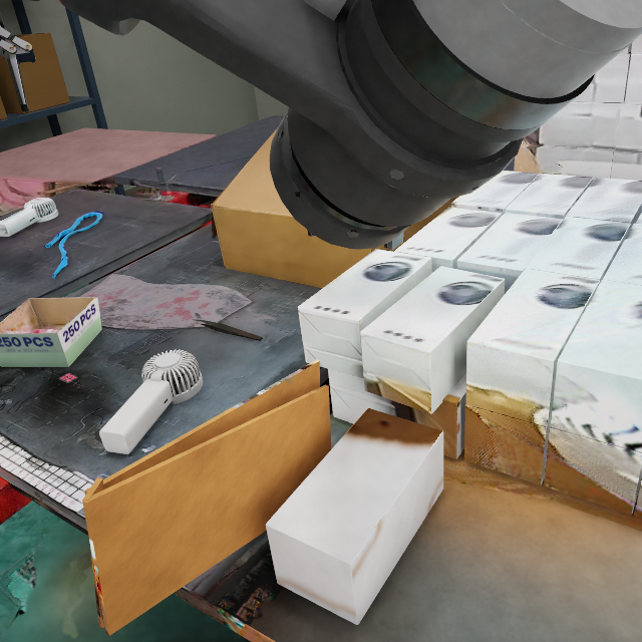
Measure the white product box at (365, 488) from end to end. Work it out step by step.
Physical size ≈ 15.3 cm
Endpoints: (299, 594), (408, 420)
Size in pixels = sqrt((408 - 299)^2 + (594 - 420)^2) = 205 px
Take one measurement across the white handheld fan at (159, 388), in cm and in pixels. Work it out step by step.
Physical size ≈ 13.0 cm
Endpoints: (101, 440), (194, 357)
Size in pixels = sqrt((194 - 101)^2 + (440 - 357)^2) = 125 px
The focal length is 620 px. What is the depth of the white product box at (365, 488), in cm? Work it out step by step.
Depth = focal length * physical size / size in pixels = 620 * 15.3 / 205 = 46.3 cm
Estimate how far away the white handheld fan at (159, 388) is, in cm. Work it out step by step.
Depth = focal length * physical size / size in pixels = 620 * 13.0 / 125 = 64.5 cm
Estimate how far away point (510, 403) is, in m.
0.480
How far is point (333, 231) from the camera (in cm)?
26.1
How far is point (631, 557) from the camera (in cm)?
43.7
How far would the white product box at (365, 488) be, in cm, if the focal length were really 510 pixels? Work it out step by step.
Depth = focal length * physical size / size in pixels = 510 * 15.3 / 205 = 38.1 cm
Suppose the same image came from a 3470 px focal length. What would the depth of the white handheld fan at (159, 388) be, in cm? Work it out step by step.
Depth = focal length * physical size / size in pixels = 3470 * 13.0 / 125 = 360.9 cm
